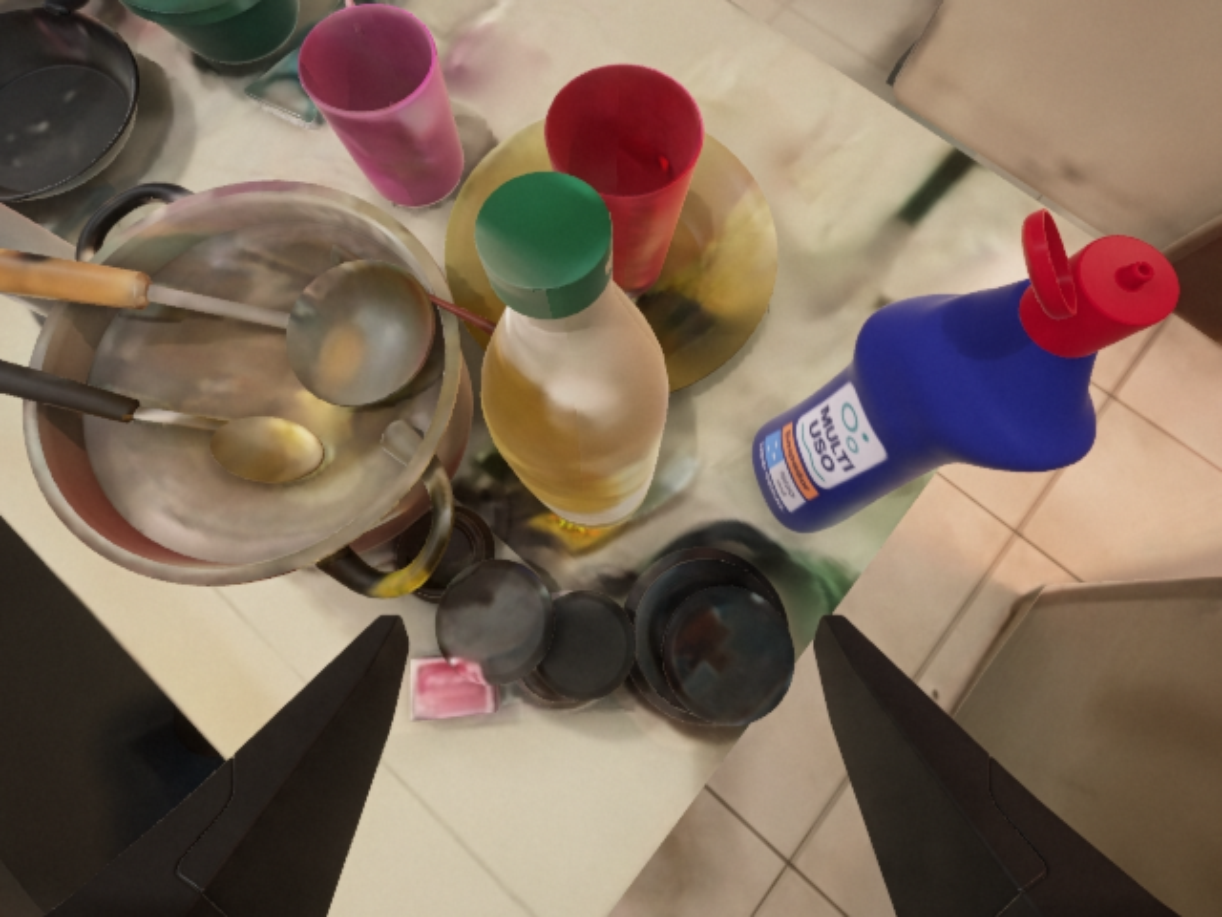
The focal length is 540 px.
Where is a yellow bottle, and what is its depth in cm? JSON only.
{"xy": [560, 411], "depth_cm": 16.9}
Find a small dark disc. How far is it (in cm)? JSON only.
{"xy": [505, 602], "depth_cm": 32.6}
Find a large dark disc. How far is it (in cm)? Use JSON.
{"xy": [716, 627], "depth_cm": 32.1}
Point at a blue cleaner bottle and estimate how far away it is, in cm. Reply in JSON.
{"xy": [919, 358], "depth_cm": 18.4}
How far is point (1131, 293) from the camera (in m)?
0.13
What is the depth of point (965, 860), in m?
0.07
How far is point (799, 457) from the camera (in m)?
0.29
